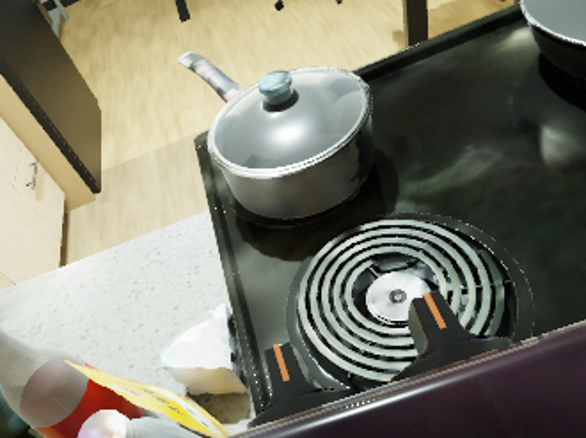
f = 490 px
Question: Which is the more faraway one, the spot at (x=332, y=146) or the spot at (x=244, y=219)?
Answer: the spot at (x=244, y=219)

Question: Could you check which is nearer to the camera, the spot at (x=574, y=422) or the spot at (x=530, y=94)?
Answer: the spot at (x=574, y=422)

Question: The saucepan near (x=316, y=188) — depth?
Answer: 0.544 m

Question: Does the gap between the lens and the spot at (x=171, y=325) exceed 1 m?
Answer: no

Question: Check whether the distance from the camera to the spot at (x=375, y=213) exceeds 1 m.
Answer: no

